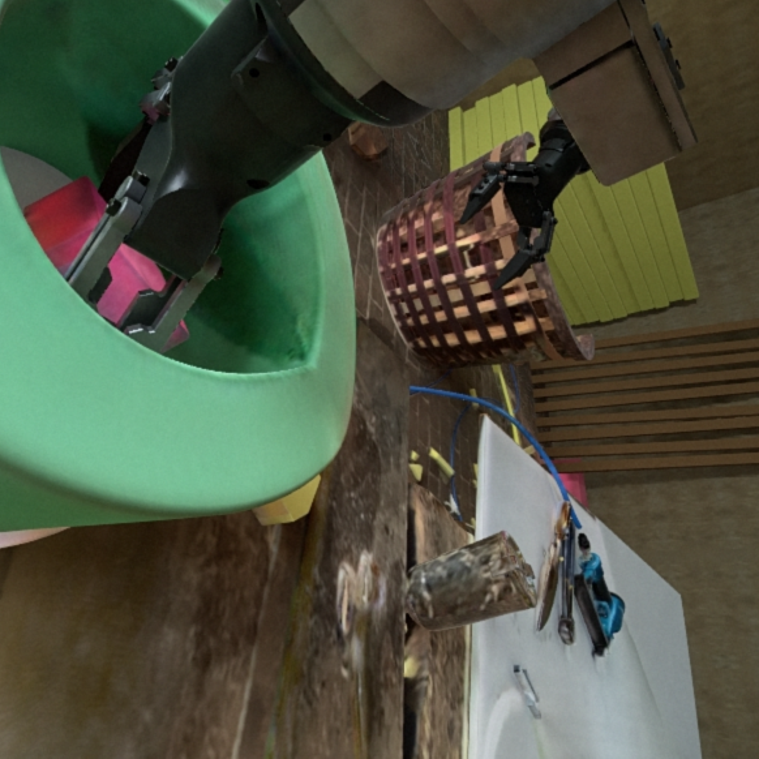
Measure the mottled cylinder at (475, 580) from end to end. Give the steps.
Real span: about 14.2 cm
Edges: (405, 598), (530, 566)
Apparent span = sqrt((530 - 405)^2 + (598 - 566)^2) = 129 px
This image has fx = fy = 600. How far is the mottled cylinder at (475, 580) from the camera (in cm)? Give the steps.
Distance from the camera = focal length * real span / apparent span = 600 * 14.2 / 129 = 66.0 cm
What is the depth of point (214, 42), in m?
0.167
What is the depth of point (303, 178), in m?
0.279
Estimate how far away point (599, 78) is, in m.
0.154
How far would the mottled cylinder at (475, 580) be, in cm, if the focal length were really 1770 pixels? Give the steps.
Distance from the camera = focal length * real span / apparent span = 1770 * 14.2 / 129 = 194.8 cm
